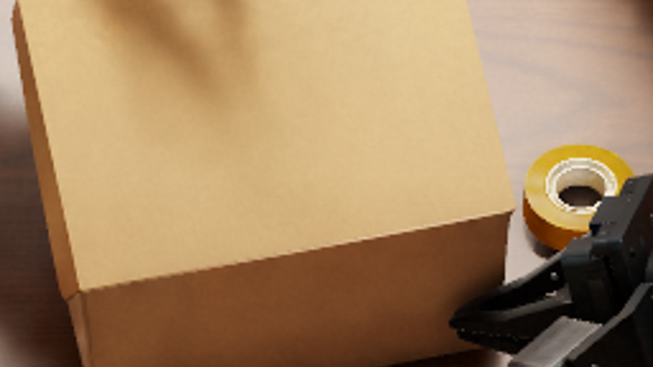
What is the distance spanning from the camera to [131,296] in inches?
46.16

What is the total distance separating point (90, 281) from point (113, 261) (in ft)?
0.043

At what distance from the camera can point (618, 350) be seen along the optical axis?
44.30 inches

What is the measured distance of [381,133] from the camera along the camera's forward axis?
3.915 feet

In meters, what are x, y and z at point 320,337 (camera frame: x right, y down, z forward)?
(-0.003, 0.070, 1.229)

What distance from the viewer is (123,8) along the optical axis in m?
1.194

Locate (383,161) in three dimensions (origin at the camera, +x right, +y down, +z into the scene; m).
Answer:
(0.025, -0.009, 1.190)

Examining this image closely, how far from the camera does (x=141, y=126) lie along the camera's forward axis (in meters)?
1.182

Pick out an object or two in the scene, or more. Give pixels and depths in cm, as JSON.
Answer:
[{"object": "cardboard box", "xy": [335, 228], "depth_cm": 118.1}]

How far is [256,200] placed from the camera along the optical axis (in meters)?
1.180

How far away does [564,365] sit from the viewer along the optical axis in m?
1.112

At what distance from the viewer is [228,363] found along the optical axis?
4.026 feet

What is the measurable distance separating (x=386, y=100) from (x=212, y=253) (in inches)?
4.09
